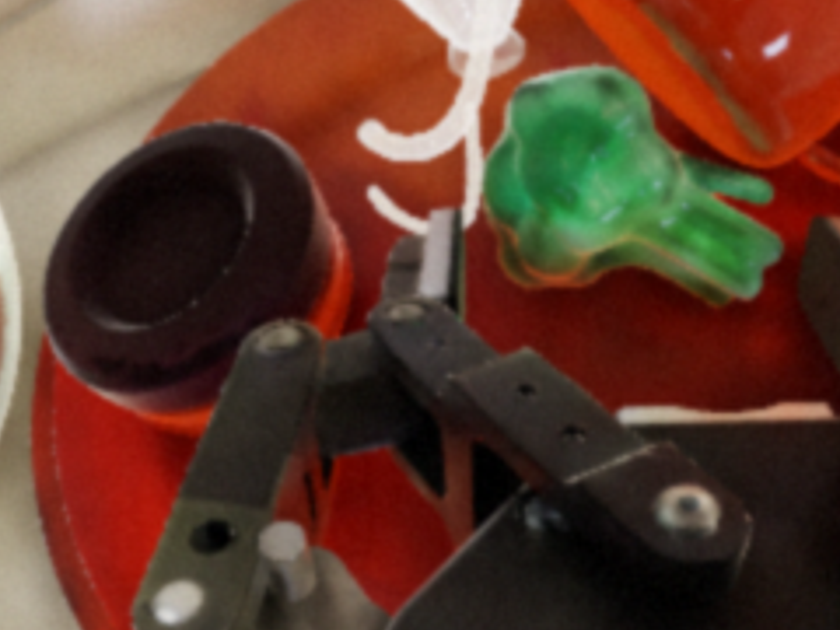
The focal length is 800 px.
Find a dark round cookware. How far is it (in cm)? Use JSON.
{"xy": [257, 222], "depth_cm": 14.6}
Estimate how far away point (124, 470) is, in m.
0.170
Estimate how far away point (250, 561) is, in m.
0.077
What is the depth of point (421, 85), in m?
0.223
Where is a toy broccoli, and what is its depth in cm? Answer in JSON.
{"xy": [628, 187], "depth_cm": 14.2}
